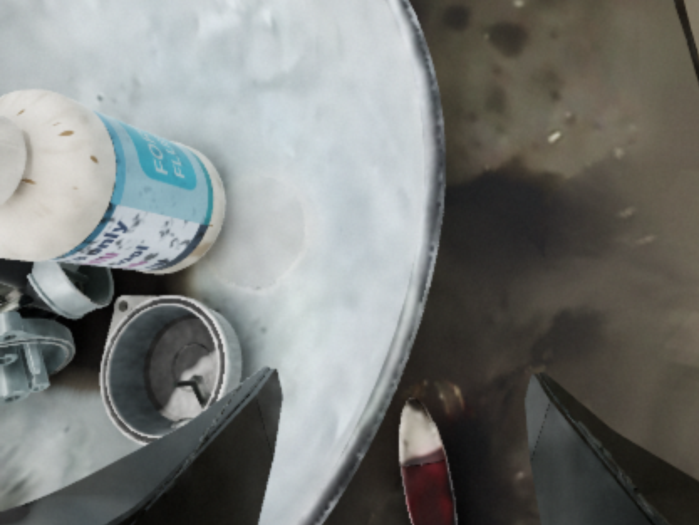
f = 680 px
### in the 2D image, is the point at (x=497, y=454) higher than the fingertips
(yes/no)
No.

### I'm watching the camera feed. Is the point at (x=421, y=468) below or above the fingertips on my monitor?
Below.

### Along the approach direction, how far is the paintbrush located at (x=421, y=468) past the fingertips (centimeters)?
3.0 cm.

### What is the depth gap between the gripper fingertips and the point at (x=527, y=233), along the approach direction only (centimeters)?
11.2 cm.

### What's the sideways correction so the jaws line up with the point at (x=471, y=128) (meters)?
0.022 m right.

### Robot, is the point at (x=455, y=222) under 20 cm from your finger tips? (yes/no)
Yes.

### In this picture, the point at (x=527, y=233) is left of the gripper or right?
Right.

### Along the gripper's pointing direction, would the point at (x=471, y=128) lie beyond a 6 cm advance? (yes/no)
Yes.

